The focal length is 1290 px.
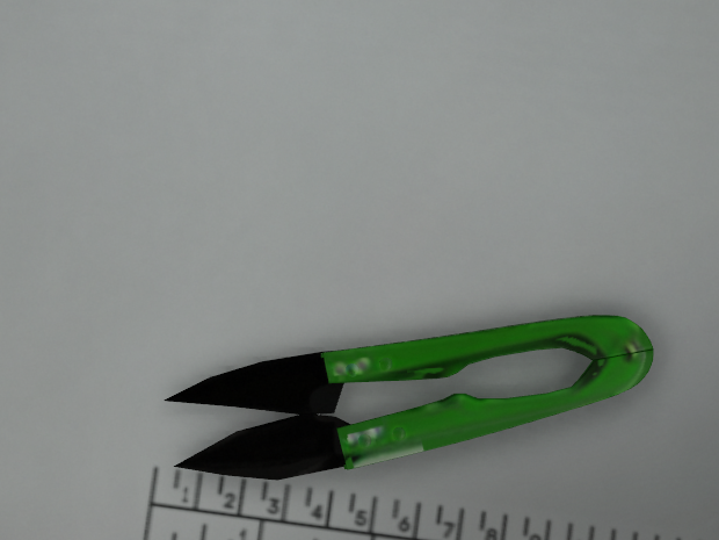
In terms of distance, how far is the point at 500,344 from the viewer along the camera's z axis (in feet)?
0.958

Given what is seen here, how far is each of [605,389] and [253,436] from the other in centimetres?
8.0

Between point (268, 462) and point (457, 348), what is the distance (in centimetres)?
4.9

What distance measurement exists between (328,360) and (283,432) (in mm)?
19

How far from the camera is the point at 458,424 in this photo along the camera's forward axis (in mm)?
291

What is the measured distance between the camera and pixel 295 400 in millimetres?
291

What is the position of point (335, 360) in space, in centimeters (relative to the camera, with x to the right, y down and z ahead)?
(-0.5, 2.0, 29.0)

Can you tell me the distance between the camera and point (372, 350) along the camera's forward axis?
0.953 ft

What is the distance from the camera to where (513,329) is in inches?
11.50

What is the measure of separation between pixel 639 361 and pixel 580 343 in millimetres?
14

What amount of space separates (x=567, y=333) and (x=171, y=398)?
90 millimetres

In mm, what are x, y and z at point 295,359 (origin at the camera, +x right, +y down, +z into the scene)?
(-15, 20, 291)

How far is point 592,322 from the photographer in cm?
29.3

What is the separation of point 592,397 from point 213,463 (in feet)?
0.282

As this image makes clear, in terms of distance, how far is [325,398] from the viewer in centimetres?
29.2

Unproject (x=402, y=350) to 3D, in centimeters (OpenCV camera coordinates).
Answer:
(1.0, 1.8, 29.1)

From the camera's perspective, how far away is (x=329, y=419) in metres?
0.291

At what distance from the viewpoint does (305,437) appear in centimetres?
29.0
